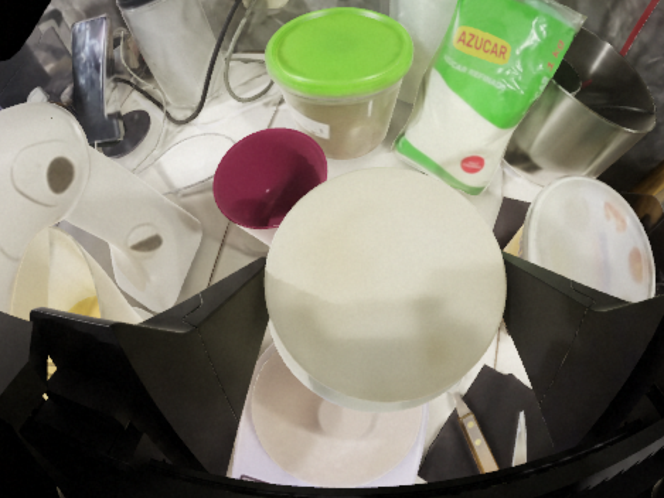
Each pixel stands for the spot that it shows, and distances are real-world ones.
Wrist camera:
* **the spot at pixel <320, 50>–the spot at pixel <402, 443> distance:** 0.354 metres.
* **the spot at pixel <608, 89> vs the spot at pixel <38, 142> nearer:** The spot at pixel <38, 142>.
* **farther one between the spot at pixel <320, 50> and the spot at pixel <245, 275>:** The spot at pixel <320, 50>.
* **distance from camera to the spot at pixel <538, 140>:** 0.266 metres.
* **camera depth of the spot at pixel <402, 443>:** 0.227 metres.
